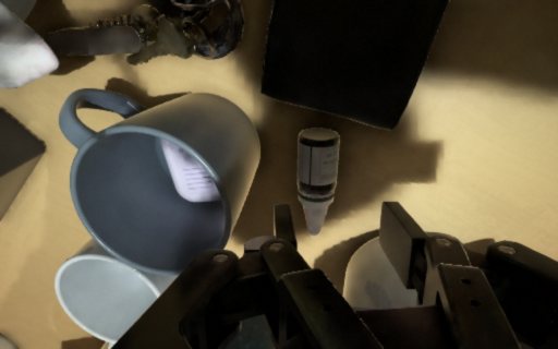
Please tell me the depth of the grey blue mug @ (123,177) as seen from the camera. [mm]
233 mm

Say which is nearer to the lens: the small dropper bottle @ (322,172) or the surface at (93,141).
The surface at (93,141)

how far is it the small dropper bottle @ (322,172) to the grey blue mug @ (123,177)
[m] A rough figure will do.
0.12 m

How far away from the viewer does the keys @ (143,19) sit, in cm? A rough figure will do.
23 cm

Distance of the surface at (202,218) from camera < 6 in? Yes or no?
No

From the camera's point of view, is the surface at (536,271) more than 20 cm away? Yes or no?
No

